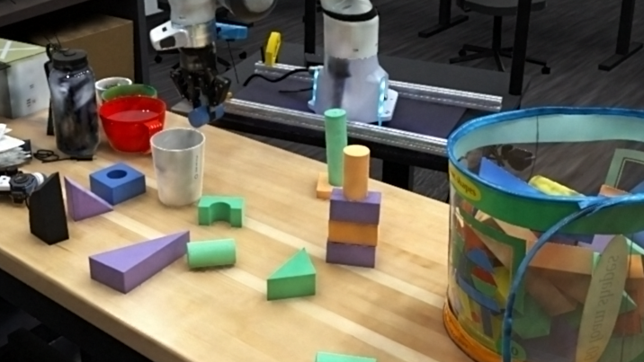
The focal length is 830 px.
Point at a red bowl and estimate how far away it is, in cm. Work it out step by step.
Location: (134, 131)
Opposite edges: (101, 124), (164, 124)
Span in pixels = 164 - 101 = 63 px
Physical span ≈ 12.8 cm
Depth = focal length · physical span / span in pixels = 830 · 12.8 / 63 = 168.6 cm
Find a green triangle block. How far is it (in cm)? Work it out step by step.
Location: (293, 275)
Opposite edges: (269, 276), (314, 270)
Span in pixels = √((314 - 269)² + (276 - 270)²) = 45 px
Physical span ≈ 6.7 cm
Depth = focal length · physical span / span in pixels = 830 · 6.7 / 45 = 123.6 cm
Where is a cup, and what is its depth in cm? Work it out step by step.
Location: (173, 165)
Opposite edges: (177, 128), (177, 206)
Span in pixels = 206 - 128 = 78 px
Physical span ≈ 14.3 cm
Depth = focal length · physical span / span in pixels = 830 · 14.3 / 78 = 152.2 cm
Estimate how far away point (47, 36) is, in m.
2.503
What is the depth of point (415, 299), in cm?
120.0
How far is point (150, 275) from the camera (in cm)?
126.9
